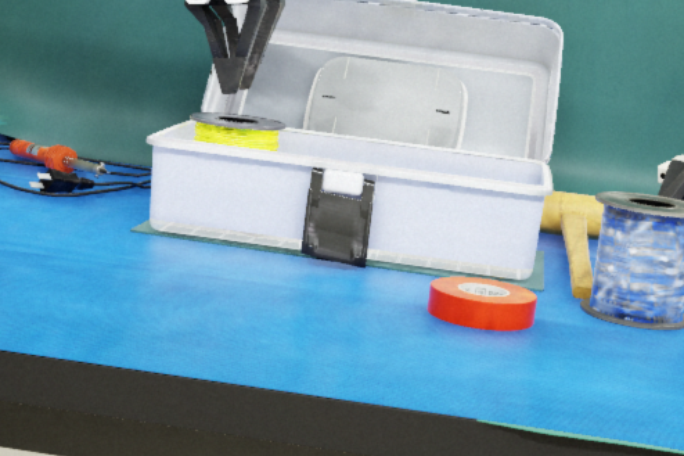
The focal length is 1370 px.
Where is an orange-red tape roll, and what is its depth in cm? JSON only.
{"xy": [495, 304], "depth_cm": 89.7}
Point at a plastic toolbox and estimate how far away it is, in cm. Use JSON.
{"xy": [388, 180], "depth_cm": 104.4}
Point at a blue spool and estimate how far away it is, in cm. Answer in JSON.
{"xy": [630, 232], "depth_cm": 95.8}
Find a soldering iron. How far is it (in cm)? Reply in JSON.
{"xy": [53, 160], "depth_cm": 127.6}
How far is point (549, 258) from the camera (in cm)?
117.5
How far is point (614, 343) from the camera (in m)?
0.909
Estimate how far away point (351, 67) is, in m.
1.344
